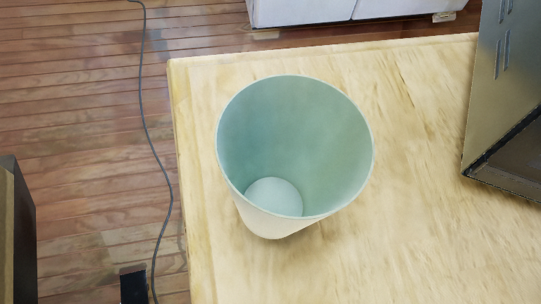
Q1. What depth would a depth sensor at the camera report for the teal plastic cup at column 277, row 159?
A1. 30.3 cm

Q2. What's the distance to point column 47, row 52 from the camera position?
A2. 143.4 cm

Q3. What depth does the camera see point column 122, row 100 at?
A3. 137.7 cm

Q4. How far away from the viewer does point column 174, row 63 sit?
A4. 37.7 cm

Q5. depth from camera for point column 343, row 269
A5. 30.5 cm

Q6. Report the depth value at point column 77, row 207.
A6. 119.9 cm

